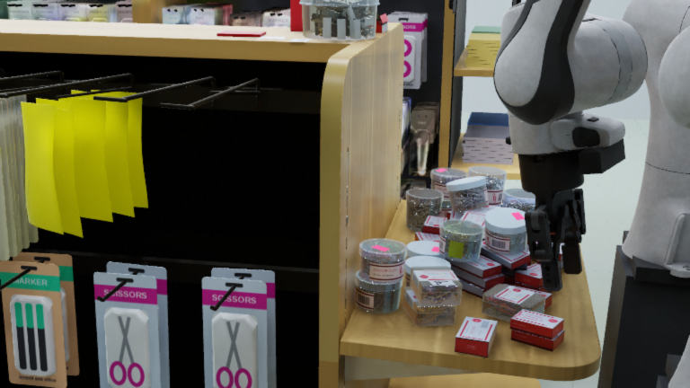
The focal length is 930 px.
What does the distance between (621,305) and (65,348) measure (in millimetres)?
821

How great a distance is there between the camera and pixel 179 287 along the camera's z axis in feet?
4.698

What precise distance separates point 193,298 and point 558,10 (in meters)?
0.755

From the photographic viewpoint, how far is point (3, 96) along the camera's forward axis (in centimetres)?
109.0

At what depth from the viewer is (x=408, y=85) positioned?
2799 millimetres

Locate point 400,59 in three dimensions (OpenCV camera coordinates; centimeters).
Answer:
(9.1, -22.2, 154.0)

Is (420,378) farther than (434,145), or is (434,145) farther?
(434,145)

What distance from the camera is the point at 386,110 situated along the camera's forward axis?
1.405 m

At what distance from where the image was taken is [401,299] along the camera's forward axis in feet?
4.001

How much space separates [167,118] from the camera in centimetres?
136.5

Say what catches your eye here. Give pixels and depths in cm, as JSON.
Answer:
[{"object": "white-lidded tub", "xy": [505, 242], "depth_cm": 124.9}, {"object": "white lid tub", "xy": [473, 196], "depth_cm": 139.0}]

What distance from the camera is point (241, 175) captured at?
4.486 feet

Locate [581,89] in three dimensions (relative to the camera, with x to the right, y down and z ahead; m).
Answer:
(0.246, -0.109, 0.972)

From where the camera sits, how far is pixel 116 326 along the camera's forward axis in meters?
1.280

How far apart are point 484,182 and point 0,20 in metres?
0.799

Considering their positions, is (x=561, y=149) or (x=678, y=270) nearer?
(x=561, y=149)

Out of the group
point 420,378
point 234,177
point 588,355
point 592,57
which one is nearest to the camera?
point 592,57

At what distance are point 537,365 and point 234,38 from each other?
57.7cm
